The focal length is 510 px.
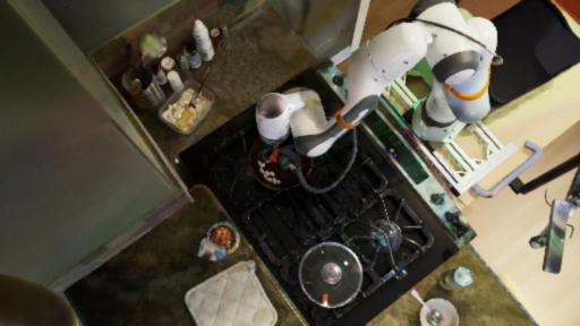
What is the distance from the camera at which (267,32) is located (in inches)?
72.55

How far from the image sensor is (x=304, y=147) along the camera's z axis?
1.29 m

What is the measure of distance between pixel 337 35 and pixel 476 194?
1.16 meters

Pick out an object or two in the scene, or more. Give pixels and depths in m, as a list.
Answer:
- glass lid [341,267]: 1.509 m
- stove grate [375,170]: 1.659 m
- black tray [559,42]: 1.688 m
- opened can [216,250]: 1.369 m

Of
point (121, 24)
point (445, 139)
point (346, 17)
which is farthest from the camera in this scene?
point (346, 17)

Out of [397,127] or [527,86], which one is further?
[397,127]

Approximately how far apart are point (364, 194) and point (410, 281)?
1.015 feet

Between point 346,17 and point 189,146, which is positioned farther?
point 346,17

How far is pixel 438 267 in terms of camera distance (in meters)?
1.60

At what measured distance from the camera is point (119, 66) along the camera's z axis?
1620mm

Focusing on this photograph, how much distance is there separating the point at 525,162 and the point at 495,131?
0.15m

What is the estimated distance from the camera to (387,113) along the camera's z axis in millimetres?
1842

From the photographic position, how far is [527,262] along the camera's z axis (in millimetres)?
2501

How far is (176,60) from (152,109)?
8.30 inches

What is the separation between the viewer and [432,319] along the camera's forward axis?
153.8cm

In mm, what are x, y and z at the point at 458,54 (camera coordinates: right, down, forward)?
(366, -236, 1104)

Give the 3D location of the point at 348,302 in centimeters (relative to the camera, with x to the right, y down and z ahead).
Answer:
(18.0, 43.1, 156.0)

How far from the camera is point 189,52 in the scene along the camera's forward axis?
170.5 cm
